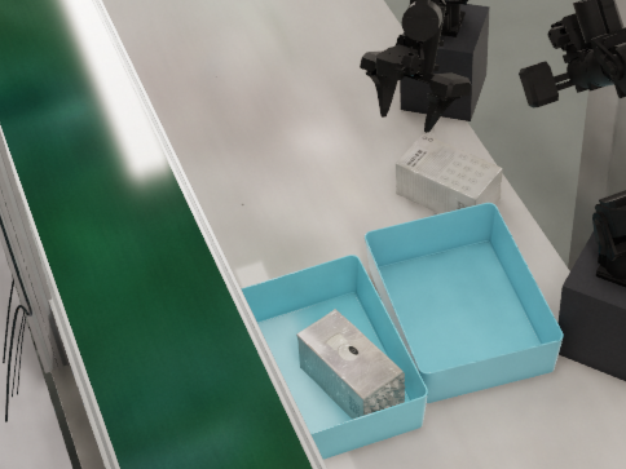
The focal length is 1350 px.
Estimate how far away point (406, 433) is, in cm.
216.0
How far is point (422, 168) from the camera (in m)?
2.448
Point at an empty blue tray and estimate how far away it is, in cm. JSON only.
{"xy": [441, 274], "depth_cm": 237.4}
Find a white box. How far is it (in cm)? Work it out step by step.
Location: (470, 178)
Edge pixels: (434, 211), (461, 149)
Size in pixels = √((461 − 434)² + (211 − 149)²) = 68 px
Physical size ≈ 12.3 cm
Distance = focal length × physical size / size in pixels = 1350 × 12.3 / 68 = 244.2 cm
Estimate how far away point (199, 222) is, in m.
2.290
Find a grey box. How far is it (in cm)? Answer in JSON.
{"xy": [334, 344], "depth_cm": 218.2}
